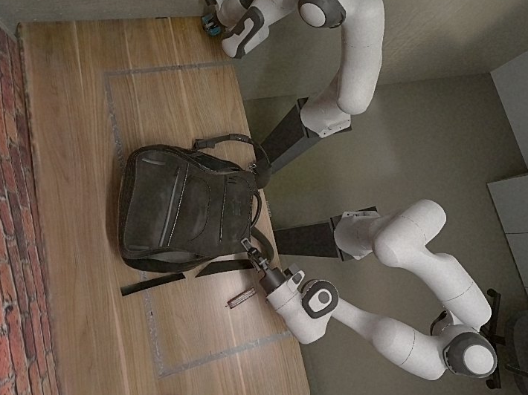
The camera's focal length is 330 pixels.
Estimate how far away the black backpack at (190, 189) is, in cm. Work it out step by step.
True size ≈ 39.1 cm
Edges: (184, 148), (201, 264)
Size in the image = √((201 − 184)² + (264 − 148)²) = 117 px
Distance from the camera = focal length × true size / size in the image = 330 × 39.1 / 117 = 110.3 cm
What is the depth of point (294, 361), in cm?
113.7
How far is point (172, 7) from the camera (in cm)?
127.1
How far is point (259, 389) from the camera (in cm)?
109.0
